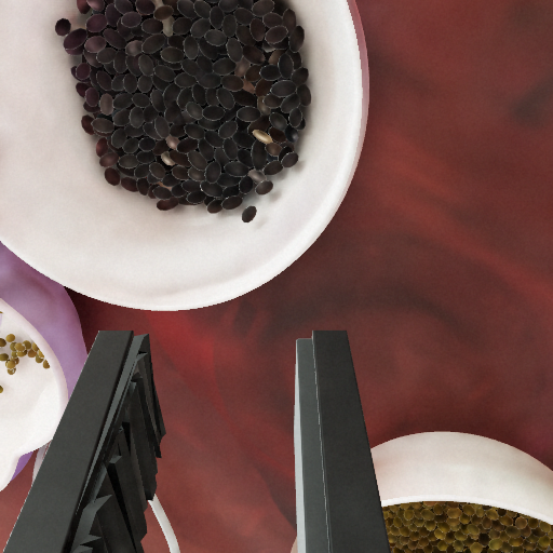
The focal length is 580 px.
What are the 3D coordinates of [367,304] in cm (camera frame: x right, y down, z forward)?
(3.5, 1.1, 22.0)

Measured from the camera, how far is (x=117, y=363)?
101mm

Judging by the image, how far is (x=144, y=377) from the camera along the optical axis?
105 millimetres

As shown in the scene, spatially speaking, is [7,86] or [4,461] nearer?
[7,86]

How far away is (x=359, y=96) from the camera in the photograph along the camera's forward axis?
0.13 metres

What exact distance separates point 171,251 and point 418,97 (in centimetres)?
9.4

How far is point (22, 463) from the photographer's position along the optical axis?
0.807 feet

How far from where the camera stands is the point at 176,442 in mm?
271

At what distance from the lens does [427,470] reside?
18.5 cm

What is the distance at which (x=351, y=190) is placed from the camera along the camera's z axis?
20.3 cm

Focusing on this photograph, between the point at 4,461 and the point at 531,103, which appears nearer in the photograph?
the point at 531,103

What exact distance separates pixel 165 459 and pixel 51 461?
203mm

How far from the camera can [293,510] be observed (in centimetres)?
27.5

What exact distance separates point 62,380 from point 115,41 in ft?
0.39

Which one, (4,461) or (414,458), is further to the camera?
(4,461)

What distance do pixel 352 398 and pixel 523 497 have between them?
0.11m

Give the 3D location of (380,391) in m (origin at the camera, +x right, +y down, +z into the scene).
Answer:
(0.043, 0.047, 0.236)
